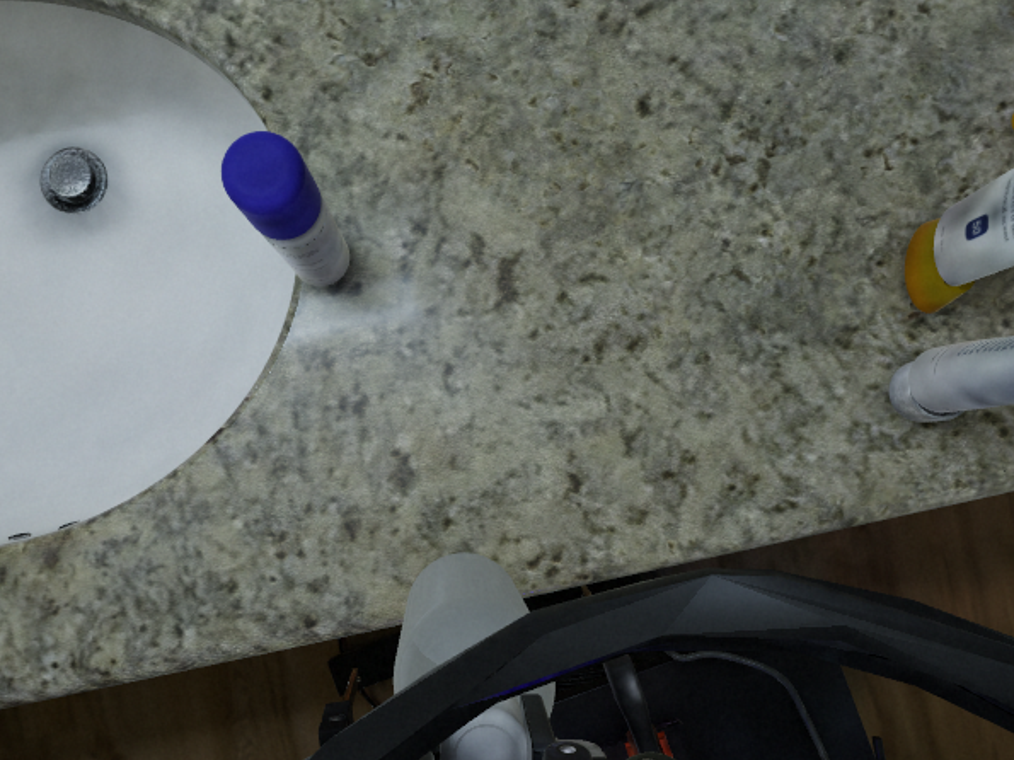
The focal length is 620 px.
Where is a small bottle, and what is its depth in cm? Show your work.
Pixel: (309, 249)
Edge pixels: (288, 264), (338, 231)
Size in the image = sqrt((338 - 288)^2 + (264 - 231)^2) = 60 px
Real size: about 3.3 cm
Depth = focal length * real size / size in the image = 620 * 3.3 / 60 = 34.1 cm
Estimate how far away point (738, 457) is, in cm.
37.4
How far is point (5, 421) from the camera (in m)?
0.497
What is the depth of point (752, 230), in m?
0.377
